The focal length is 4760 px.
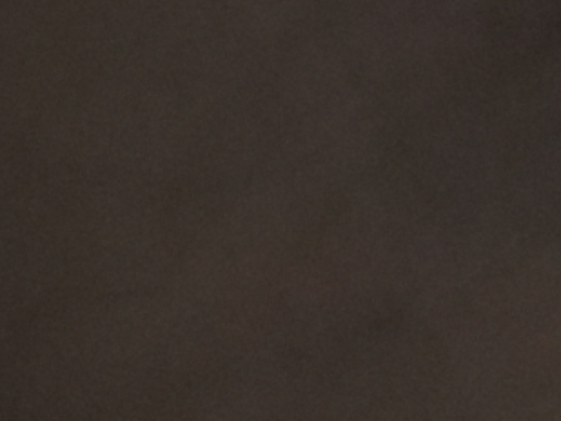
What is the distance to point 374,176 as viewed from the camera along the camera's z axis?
4.472 m

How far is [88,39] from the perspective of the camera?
455.7cm

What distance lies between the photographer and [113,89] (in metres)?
4.533

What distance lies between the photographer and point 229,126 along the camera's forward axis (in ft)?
14.786

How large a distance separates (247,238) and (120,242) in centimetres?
12.0

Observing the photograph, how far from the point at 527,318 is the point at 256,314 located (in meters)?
0.252

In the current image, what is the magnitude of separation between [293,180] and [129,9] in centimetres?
24.3

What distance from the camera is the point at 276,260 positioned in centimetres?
444.6

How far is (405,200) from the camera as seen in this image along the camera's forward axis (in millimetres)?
4459

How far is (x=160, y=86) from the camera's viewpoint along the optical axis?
14.863 feet

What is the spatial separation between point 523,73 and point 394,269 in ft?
0.765

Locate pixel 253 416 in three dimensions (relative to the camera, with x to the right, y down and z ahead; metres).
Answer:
(-0.025, 0.190, 4.385)

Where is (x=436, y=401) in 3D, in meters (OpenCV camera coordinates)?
(0.144, 0.176, 4.374)

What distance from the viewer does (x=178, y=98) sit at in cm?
452.3

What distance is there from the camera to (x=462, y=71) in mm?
4508

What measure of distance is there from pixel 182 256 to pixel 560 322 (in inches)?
14.19

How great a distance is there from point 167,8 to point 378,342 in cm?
40.6

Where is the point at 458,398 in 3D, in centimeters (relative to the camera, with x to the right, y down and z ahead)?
(16.4, 17.3, 437.4)
